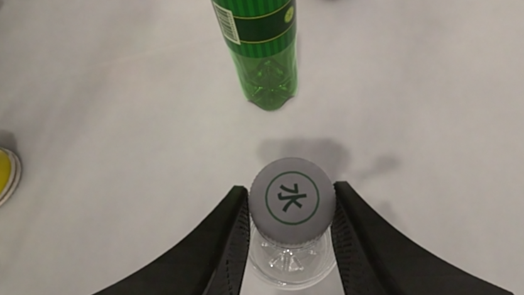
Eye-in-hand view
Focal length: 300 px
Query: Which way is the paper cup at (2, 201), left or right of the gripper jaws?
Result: left
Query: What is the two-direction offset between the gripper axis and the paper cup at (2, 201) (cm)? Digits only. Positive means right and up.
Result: [-27.4, -9.8]
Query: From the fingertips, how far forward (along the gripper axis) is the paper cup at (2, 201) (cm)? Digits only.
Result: 14.6
